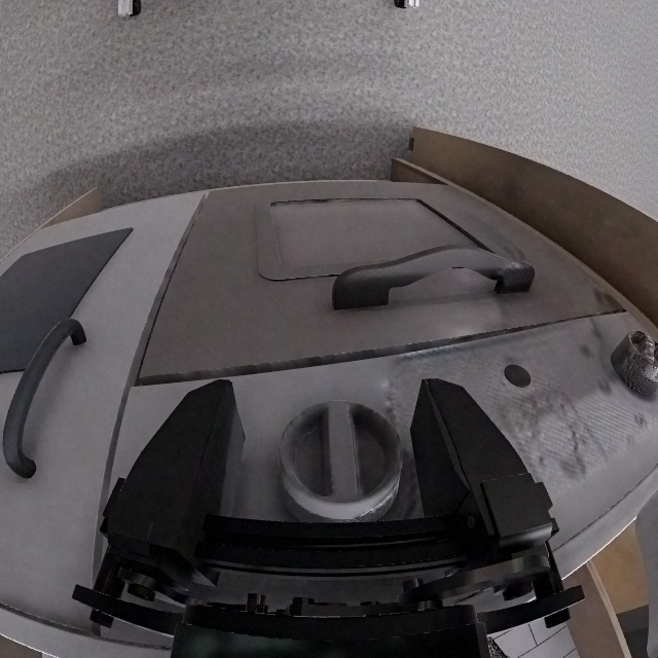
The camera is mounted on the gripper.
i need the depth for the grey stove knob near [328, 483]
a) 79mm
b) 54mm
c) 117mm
a
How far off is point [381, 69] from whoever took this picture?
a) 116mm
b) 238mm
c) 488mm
c
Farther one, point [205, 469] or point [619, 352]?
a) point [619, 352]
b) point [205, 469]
a
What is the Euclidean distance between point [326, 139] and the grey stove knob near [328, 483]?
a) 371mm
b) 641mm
b
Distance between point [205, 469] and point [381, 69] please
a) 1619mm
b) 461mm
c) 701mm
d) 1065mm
c
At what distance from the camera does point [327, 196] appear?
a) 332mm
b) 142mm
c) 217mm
a
